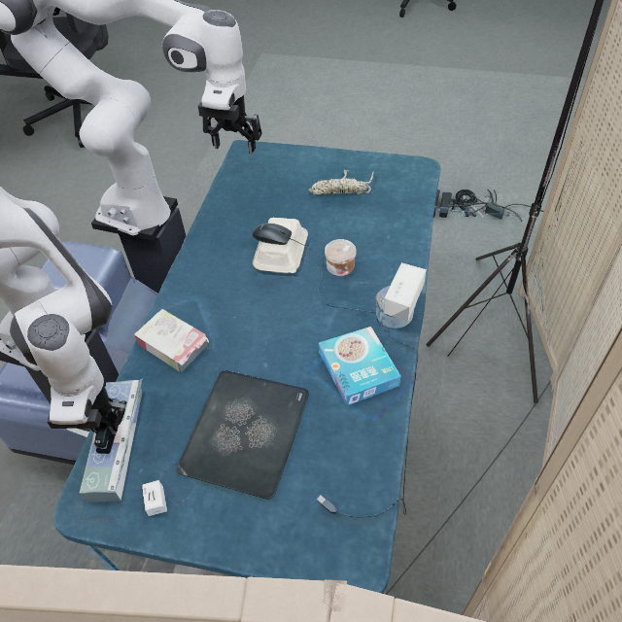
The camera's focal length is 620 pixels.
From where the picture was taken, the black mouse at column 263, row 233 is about 1.68 m away.
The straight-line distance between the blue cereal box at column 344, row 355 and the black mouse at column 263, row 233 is 0.43 m.
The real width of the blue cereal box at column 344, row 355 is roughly 0.14 m.
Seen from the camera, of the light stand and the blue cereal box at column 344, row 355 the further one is the light stand.
